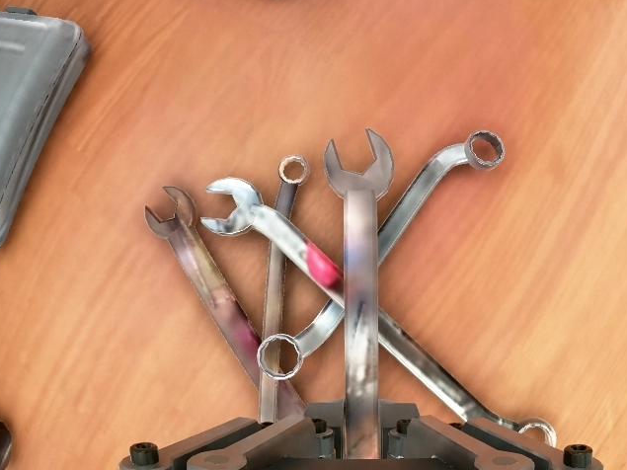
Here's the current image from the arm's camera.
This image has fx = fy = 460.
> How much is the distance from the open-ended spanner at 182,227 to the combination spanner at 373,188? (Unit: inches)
3
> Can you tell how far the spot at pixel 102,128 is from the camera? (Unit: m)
0.22
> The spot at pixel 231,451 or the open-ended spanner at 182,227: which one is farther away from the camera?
open-ended spanner at 182,227
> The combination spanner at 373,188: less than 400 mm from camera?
yep
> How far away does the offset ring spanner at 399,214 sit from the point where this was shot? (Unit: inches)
8
